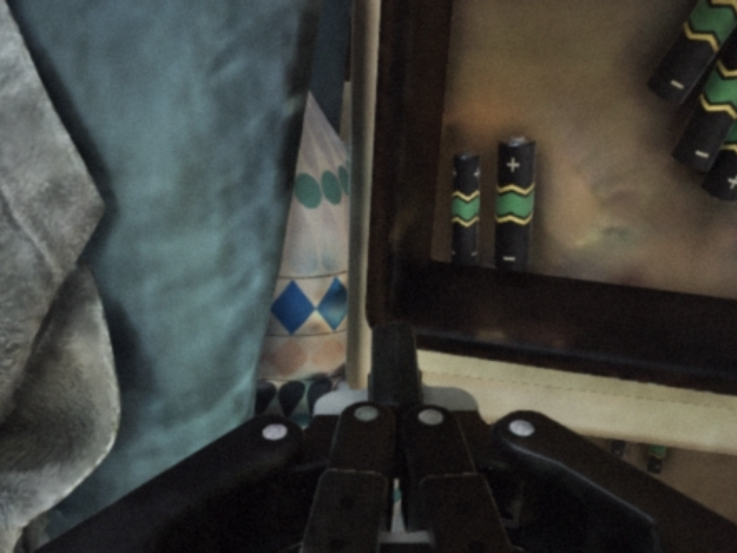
Input: Check: the spot at (32, 179) nearer than 0.3 m to camera? True or false?
Output: true
Input: What distance is the small battery near (463, 256) from the camera at?
Output: 0.267 m
Input: Of the large battery near (509, 228) and the spot at (18, 416), which has the smaller depth?
Output: the large battery near (509, 228)
Input: Of the two, the spot at (224, 62) and the spot at (560, 278), which is closest to the camera?
Output: the spot at (224, 62)
